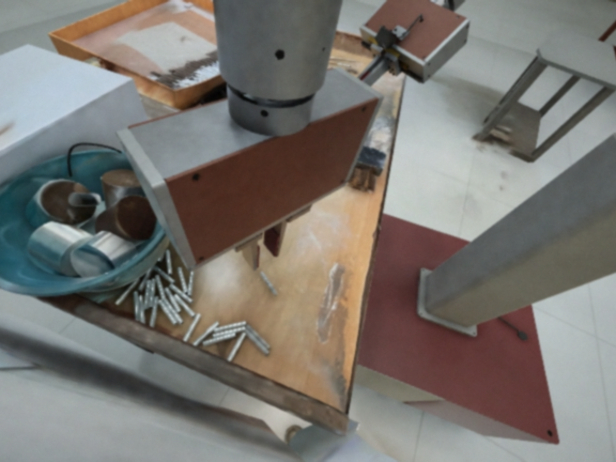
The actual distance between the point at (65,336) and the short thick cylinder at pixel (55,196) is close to 1.01 m.
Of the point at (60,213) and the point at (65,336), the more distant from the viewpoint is the point at (65,336).
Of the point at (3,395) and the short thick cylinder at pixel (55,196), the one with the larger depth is the short thick cylinder at pixel (55,196).
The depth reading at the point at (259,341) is 0.25 m.
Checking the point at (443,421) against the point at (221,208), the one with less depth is the point at (221,208).
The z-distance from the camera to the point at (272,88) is 0.11 m.
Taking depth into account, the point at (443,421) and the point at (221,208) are 1.21 m apart.
